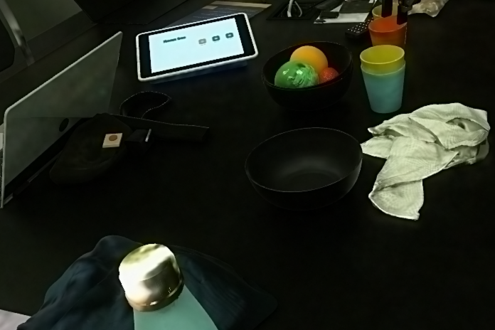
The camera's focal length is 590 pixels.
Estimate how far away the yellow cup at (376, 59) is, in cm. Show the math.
Physical size ~ 7.4 cm
Endpoints: (360, 59), (403, 59)
Size in the image = 403 - 360 = 43 px
Depth = focal length * physical size / size in the image = 590 * 7.4 / 43 = 101.5 cm
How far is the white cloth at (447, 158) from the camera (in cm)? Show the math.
Physical size ~ 16.4 cm
Endpoints: (382, 168), (488, 152)
Size in the image = sqrt((488 - 382)**2 + (168 - 152)**2) = 107 px
Depth = focal length * physical size / size in the image = 590 * 16.4 / 107 = 90.4 cm
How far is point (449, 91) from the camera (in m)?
1.107
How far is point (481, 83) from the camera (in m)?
1.117
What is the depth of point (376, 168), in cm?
92.1
